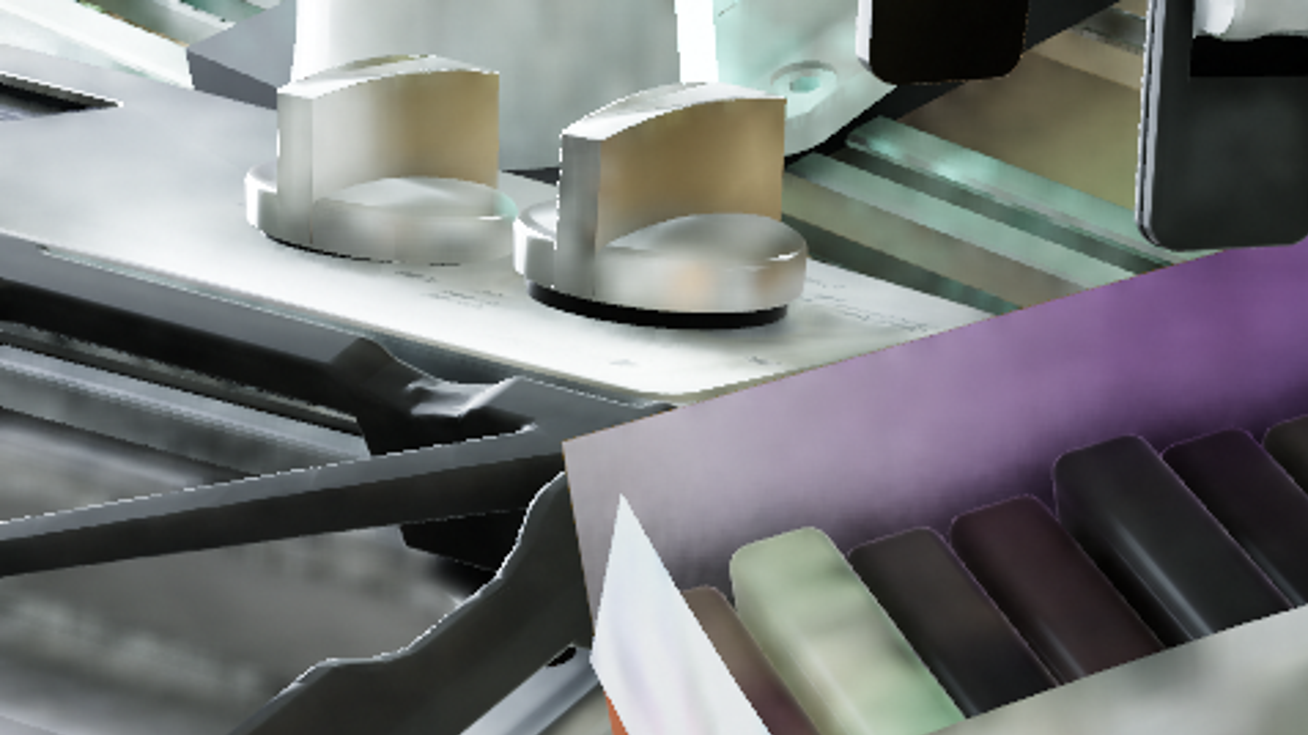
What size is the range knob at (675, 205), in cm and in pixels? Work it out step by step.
Physical size ≈ 4.5 cm
Edge pixels: (535, 205), (781, 205)
Size in pixels = 781 − 535 = 246 px
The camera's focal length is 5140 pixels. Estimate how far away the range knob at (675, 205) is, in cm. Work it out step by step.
Depth = focal length × physical size / size in pixels = 5140 × 4.5 / 246 = 94.0 cm
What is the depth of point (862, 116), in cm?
127.7
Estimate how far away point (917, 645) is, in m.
0.623
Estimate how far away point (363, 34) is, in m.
1.261
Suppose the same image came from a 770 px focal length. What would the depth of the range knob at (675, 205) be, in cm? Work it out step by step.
Depth = focal length × physical size / size in pixels = 770 × 4.5 / 246 = 14.1 cm
